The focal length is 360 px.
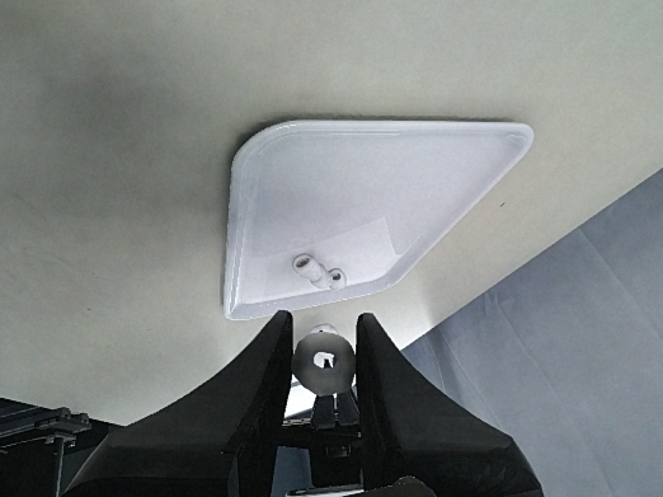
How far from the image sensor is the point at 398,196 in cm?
25.0

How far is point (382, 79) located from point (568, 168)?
237 millimetres

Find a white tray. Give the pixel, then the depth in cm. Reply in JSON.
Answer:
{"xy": [379, 170], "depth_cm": 21.7}

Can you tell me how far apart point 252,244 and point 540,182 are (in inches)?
10.23

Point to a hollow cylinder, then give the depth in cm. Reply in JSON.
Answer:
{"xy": [344, 374], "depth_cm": 11.1}

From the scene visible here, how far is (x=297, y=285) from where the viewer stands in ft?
1.134

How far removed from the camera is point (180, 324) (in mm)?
363

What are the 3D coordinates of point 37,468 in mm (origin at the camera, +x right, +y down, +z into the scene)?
(-373, 278, 483)

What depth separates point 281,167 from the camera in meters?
0.189

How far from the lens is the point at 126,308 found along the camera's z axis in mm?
295

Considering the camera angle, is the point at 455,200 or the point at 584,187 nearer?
the point at 455,200

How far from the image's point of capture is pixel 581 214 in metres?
0.437

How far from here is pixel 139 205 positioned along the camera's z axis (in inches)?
7.53

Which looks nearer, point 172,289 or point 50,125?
point 50,125

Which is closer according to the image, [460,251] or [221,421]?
[221,421]

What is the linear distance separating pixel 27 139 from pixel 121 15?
66 mm

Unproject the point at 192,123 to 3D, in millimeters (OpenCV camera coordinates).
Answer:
(-60, -55, 155)

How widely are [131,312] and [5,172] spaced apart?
177 mm

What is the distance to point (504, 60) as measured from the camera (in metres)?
0.173
